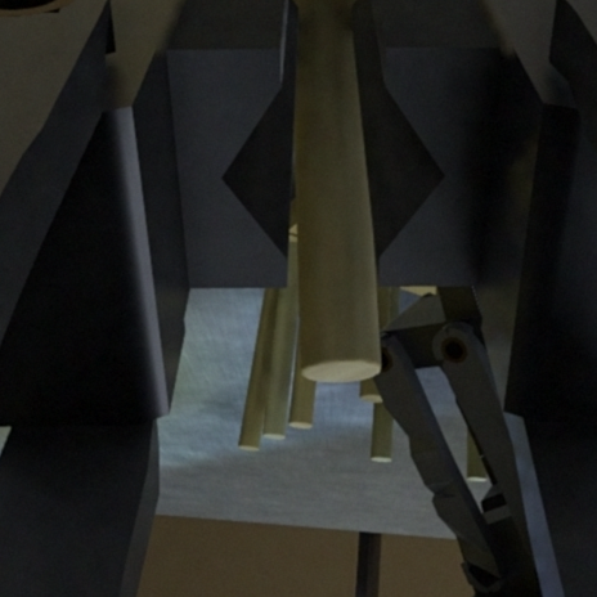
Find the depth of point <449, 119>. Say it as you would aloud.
six centimetres
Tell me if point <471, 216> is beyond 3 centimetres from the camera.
yep
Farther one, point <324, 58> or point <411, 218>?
point <324, 58>
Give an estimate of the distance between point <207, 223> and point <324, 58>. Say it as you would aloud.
five centimetres
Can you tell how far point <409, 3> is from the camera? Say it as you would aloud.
seven centimetres
